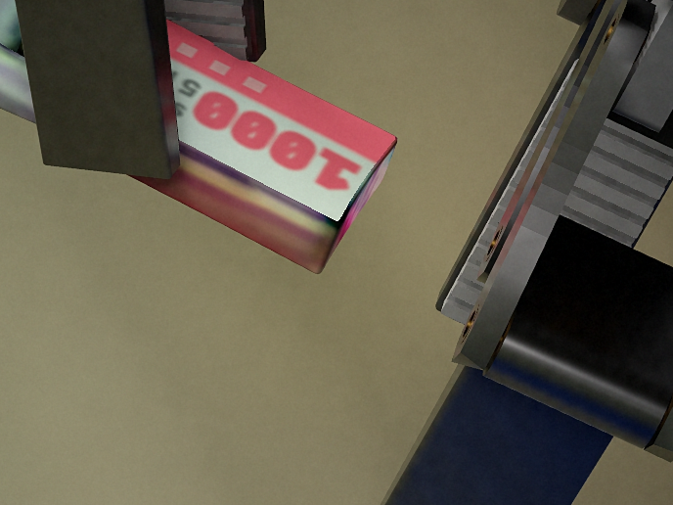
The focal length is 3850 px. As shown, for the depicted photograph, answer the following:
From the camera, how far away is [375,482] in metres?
0.77

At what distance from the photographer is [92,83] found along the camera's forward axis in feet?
2.09

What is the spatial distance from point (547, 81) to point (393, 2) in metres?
0.04

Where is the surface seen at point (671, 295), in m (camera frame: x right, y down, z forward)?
(0.046, 0.006, 0.532)

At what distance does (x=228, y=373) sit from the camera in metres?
0.79

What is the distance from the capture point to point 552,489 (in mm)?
555

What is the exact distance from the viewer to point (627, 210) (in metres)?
0.61

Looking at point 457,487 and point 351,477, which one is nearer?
point 457,487

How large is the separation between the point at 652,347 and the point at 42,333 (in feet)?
0.93

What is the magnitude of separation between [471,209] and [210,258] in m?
0.07

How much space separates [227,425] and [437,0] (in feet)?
0.58

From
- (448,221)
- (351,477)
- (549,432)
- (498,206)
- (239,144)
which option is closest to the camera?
(549,432)

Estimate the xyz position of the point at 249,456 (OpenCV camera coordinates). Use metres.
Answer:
(-0.017, 0.041, 0.766)

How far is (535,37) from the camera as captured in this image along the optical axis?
910 mm

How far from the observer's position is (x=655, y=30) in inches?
19.86

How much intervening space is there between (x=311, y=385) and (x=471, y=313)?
269mm

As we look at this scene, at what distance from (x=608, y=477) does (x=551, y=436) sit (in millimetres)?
237

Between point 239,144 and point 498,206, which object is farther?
point 239,144

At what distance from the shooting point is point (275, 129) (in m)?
0.66

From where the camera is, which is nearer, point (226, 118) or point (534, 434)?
point (534, 434)

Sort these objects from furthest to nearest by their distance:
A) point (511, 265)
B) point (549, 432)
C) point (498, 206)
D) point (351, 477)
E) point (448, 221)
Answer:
1. point (448, 221)
2. point (351, 477)
3. point (498, 206)
4. point (549, 432)
5. point (511, 265)

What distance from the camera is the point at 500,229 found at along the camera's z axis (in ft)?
1.75

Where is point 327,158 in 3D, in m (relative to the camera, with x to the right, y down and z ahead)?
(-0.002, -0.016, 0.658)
